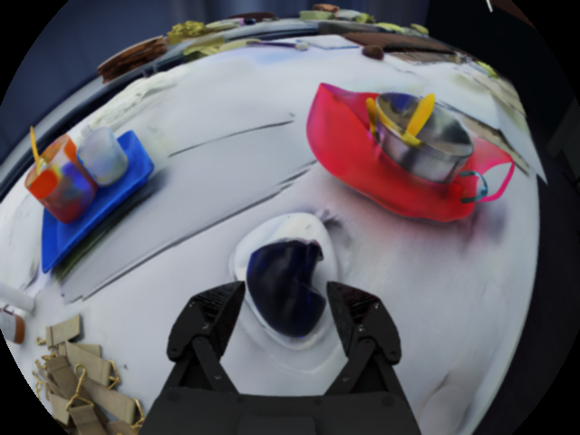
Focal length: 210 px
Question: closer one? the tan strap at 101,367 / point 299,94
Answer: the tan strap at 101,367

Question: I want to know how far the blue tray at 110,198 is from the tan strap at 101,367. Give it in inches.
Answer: 11.1 in

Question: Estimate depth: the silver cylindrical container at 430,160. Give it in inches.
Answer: 7.4 in

